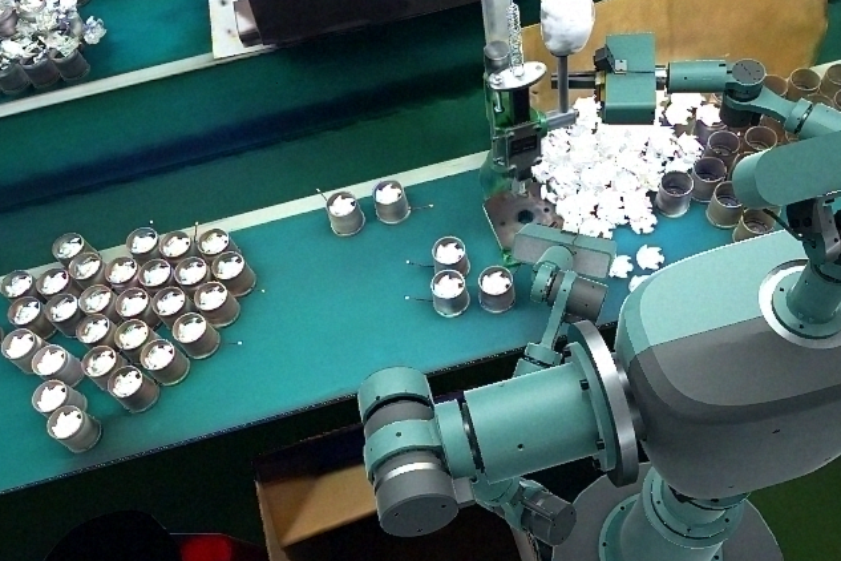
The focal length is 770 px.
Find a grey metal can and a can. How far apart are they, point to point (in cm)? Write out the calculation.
Grey metal can: pixel (671, 209), depth ≈ 137.7 cm
Can: pixel (130, 394), depth ≈ 124.5 cm
Gap in the image plane ≈ 95.9 cm
Depth gap = 137.7 - 124.5 = 13.2 cm
Total distance = √(gap in the image plane² + depth gap²) = √(95.9² + 13.2²) = 96.8 cm
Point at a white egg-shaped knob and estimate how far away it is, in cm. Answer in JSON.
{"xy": [566, 36], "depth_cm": 106.6}
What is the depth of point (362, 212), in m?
1.445
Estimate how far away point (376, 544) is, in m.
1.911
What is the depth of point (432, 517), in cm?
71.7
